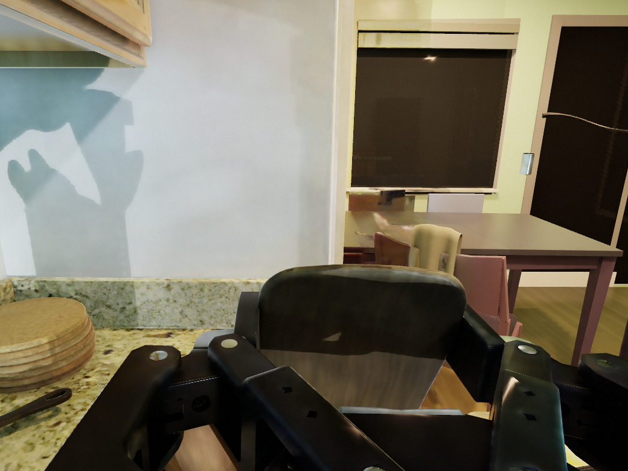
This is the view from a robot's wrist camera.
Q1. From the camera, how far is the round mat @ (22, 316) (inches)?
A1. roughly 25.0 inches

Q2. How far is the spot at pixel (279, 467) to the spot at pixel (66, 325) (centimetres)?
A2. roughly 66.5 centimetres

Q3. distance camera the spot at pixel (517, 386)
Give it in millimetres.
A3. roughly 95 millimetres

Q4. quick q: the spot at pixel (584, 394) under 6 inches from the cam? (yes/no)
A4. yes

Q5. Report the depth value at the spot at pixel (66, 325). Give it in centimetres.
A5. roughly 61.2 centimetres

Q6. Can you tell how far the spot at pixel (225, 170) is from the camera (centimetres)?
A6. roughly 72.2 centimetres

